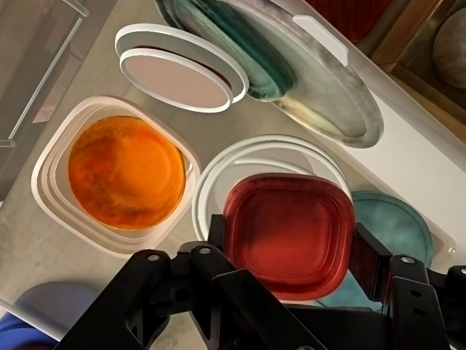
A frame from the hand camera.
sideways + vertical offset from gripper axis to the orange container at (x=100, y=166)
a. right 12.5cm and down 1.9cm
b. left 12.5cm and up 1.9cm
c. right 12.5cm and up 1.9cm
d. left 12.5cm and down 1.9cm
b
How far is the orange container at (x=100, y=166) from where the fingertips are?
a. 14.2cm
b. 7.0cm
a
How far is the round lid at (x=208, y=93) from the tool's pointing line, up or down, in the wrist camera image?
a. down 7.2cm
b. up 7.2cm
b
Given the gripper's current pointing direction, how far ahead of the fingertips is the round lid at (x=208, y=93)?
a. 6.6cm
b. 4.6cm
b
